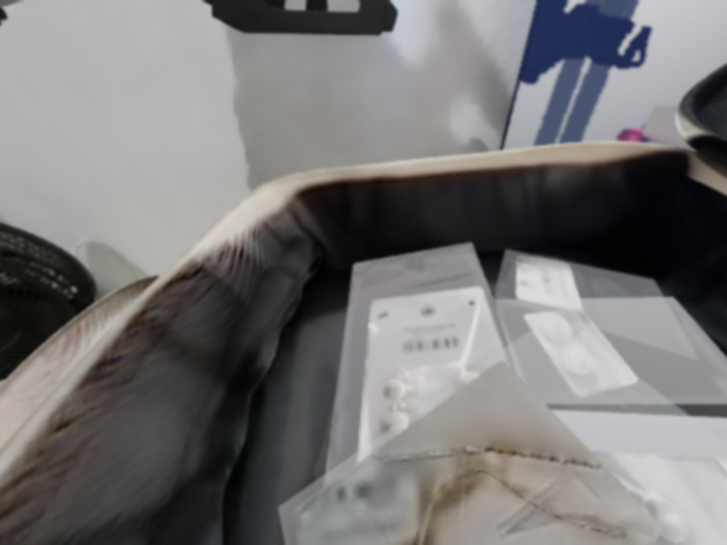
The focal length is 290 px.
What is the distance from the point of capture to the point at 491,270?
0.154 m

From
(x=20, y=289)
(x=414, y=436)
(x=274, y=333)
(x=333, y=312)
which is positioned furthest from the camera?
(x=20, y=289)

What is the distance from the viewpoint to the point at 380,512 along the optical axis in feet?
0.254

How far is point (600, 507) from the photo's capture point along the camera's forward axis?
0.064 metres

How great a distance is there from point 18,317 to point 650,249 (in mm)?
1213

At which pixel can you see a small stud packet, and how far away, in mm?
(541, 283), 138 mm

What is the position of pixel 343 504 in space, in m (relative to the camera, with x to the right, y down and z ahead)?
(-0.004, 0.064, 0.081)

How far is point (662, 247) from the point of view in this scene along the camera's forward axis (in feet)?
0.418

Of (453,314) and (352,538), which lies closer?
(352,538)

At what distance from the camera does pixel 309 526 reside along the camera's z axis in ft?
0.263

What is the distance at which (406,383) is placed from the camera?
10.6cm

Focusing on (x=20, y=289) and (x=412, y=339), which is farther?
(x=20, y=289)

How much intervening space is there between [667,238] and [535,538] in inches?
6.17

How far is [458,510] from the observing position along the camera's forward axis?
2.85 inches

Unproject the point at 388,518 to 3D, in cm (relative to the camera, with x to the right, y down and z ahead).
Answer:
(0.8, 6.6, 7.6)

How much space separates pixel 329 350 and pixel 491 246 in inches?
4.59

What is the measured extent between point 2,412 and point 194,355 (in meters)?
0.048

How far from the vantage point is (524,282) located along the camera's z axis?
0.138 m
